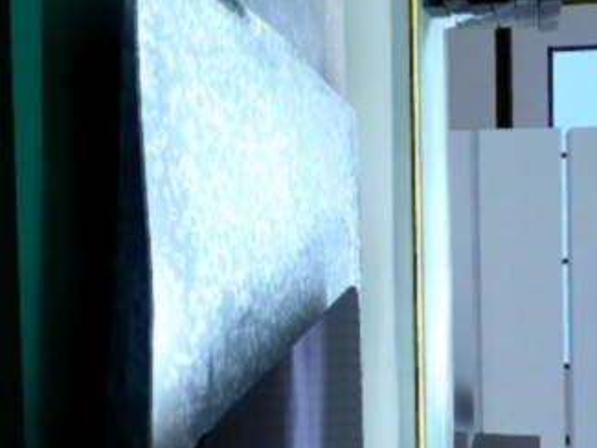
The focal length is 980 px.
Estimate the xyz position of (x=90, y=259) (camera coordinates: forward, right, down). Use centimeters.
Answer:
(25.6, -5.4, 0.9)

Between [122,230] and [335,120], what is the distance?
20.5 centimetres

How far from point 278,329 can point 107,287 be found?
0.072 m

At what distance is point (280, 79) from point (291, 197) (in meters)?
0.042

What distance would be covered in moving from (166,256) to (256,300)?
6.5cm

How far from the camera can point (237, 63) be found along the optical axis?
0.973 ft

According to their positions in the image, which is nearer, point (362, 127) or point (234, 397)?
point (234, 397)

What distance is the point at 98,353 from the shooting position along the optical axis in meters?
0.260

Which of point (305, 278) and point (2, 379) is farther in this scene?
point (305, 278)

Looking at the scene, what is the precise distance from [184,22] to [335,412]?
152 mm

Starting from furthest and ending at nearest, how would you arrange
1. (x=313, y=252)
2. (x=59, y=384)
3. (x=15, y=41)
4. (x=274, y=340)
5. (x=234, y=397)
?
(x=313, y=252) > (x=274, y=340) > (x=234, y=397) > (x=59, y=384) > (x=15, y=41)

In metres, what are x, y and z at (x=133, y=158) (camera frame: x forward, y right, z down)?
(0.256, -0.044, -0.017)

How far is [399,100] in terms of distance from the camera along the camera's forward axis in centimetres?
89.4

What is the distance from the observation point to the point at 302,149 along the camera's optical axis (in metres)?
0.373

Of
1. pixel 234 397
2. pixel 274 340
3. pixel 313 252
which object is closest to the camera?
pixel 234 397

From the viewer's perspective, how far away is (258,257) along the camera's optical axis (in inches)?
11.85

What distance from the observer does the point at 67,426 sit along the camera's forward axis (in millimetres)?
242

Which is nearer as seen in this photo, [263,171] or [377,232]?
[263,171]

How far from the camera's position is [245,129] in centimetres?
30.2

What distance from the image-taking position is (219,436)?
0.216 m

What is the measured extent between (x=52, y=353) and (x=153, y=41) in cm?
7.9

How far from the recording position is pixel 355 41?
0.670 metres

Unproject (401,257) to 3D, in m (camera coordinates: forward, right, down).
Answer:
(0.896, 0.094, 0.031)
